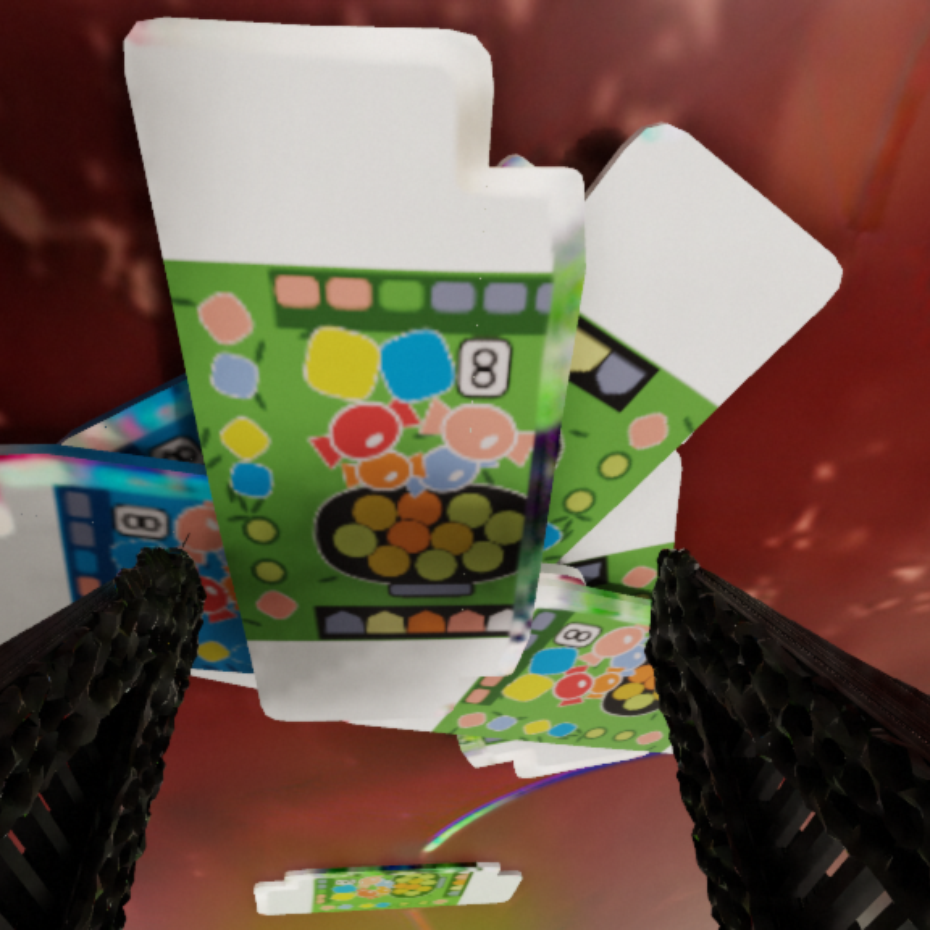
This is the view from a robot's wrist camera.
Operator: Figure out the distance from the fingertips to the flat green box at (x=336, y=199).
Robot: It measures 6.0 centimeters.
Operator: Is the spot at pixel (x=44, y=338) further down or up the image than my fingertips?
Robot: In the image, the spot at pixel (x=44, y=338) appears further up.
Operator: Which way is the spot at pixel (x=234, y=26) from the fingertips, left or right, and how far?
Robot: From here, 2.3 centimeters left.
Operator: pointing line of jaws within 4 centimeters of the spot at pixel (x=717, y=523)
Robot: no
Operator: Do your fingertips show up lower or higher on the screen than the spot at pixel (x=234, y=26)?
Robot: The fingertips are lower in the image.
